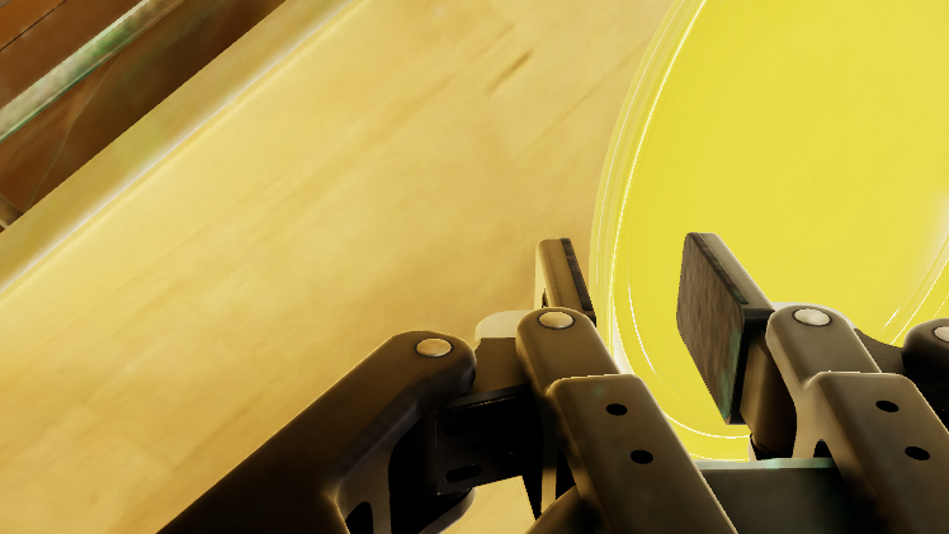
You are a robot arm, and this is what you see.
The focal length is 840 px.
**Question:** left or right to line up w/ the surface at column 473, row 24?
A: left B: right
**Answer:** A

**Question:** Along the gripper's axis, how far is the surface at column 3, row 84 ahead of the jaws?
A: 56.5 cm B: 14.8 cm C: 28.9 cm
**Answer:** C

**Question:** how far forward must the claw go to be level with the surface at column 473, row 24
**Answer:** 0.6 cm

**Question:** To aim the TCP right at the surface at column 473, row 24, is that up or down in the image?
A: up B: down
**Answer:** A

**Question:** Gripper needs to go left or right to reach the surface at column 3, row 84?
A: left B: right
**Answer:** A

